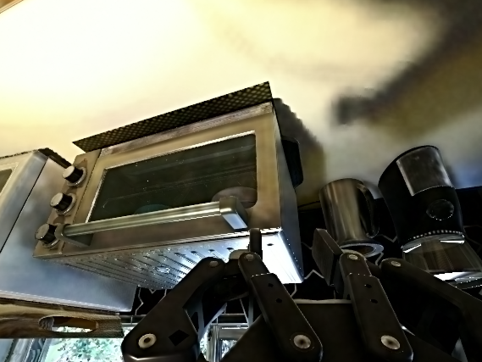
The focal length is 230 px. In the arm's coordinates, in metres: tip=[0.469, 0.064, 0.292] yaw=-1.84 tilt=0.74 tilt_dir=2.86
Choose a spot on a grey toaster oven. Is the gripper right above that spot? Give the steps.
Grey toaster oven: at (196, 214)
Going straight down, the gripper lands at: (268, 25)
Offset right in the image: about -0.083 m
Offset up in the image: about -0.075 m
Image right, in the arm's axes = (cos(yaw), sin(yaw)) = (cos(-1.84), sin(-1.84)) = (-0.266, -0.964)
Image up, in the arm's axes = (-sin(yaw), cos(yaw)) = (0.964, -0.266)
Move = offset right * image right + offset up * image up = -0.083 * (-0.266, -0.964) + (-0.075) * (0.964, -0.266) = (-0.050, 0.100) m
New position = tip + move = (0.469, 0.064) + (-0.050, 0.100) = (0.419, 0.164) m
Distance to move = sqrt((-0.050)^2 + 0.100^2) = 0.112 m
Lined up (within 0.02 m)? 0.112 >= 0.02, so no
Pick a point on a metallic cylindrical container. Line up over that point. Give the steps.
Metallic cylindrical container: at (345, 223)
Going straight down, the gripper lands at: (268, 25)
Offset right in the image: about 0.213 m
Offset up in the image: about -0.342 m
Image right, in the arm's axes = (cos(yaw), sin(yaw)) = (cos(-1.84), sin(-1.84)) = (-0.266, -0.964)
Image up, in the arm's axes = (-sin(yaw), cos(yaw)) = (0.964, -0.266)
Move = offset right * image right + offset up * image up = 0.213 * (-0.266, -0.964) + (-0.342) * (0.964, -0.266) = (-0.386, -0.114) m
New position = tip + move = (0.469, 0.064) + (-0.386, -0.114) = (0.083, -0.050) m
Distance to move = sqrt((-0.386)^2 + (-0.114)^2) = 0.402 m
Already lined up (within 0.02 m)? 0.402 >= 0.02, so no
